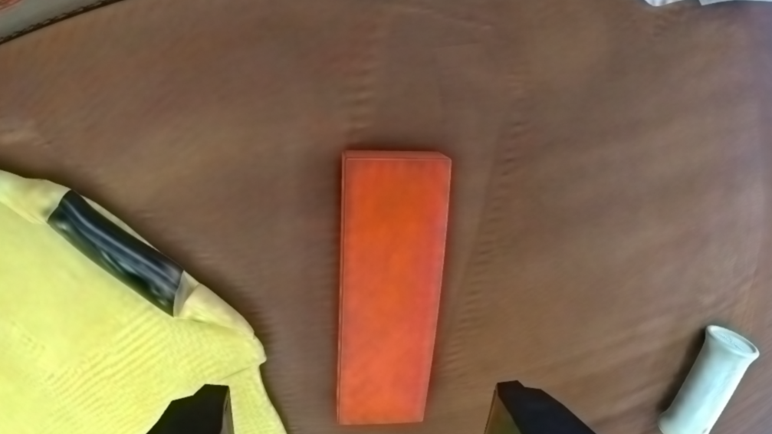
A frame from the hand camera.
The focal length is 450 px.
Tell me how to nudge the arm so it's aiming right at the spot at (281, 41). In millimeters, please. Left: 20 millimetres / up: 81 millimetres
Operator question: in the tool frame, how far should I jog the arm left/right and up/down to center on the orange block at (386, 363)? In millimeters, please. Right: 11 millimetres / down: 11 millimetres
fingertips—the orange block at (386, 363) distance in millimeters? 41 millimetres
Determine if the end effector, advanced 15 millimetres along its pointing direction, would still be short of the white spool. Yes
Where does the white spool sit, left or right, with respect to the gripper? Right
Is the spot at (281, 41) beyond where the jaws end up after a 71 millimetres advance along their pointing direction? No
